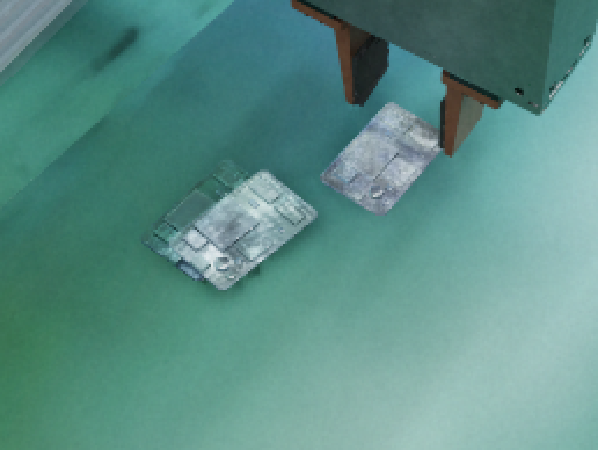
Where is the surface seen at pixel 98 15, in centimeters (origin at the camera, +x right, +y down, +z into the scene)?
(-9.9, -10.4, 69.6)

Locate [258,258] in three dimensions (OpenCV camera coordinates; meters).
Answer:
(-0.018, 0.014, 0.612)

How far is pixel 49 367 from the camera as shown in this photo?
0.579m

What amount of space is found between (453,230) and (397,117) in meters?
0.066

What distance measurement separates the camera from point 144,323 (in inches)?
23.41

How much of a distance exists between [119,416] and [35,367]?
41mm

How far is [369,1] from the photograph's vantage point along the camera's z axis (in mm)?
566

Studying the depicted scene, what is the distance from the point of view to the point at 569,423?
1.912 ft

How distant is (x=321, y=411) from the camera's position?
577 mm

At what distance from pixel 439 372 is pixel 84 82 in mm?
219

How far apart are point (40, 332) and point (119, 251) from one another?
0.051 metres

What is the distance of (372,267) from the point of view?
0.620m

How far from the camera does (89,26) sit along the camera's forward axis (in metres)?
0.691

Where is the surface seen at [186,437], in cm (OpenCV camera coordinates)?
(-4.5, 8.4, 56.5)

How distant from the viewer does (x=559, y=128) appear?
0.676m

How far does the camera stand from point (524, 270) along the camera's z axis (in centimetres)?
62.6
